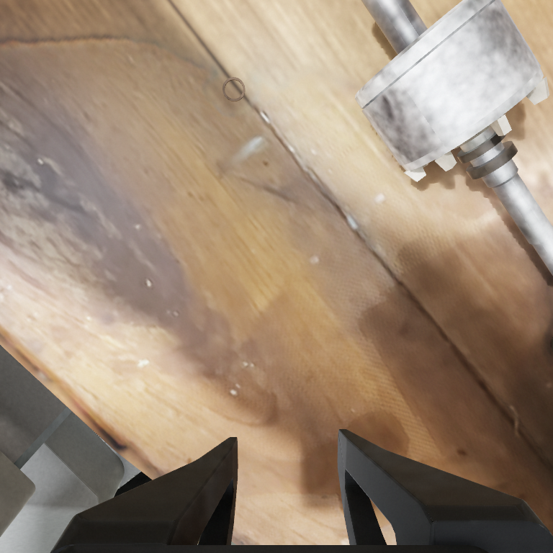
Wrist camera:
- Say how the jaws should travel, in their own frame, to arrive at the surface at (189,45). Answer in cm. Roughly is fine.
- 4 centimeters left, then 15 centimeters up, then 5 centimeters forward
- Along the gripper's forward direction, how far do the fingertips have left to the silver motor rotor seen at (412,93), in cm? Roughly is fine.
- 1 centimeter
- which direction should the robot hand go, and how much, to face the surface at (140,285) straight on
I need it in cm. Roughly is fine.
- 6 centimeters left, then 5 centimeters up
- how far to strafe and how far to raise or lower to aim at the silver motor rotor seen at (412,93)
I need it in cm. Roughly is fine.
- 4 centimeters right, then 12 centimeters up
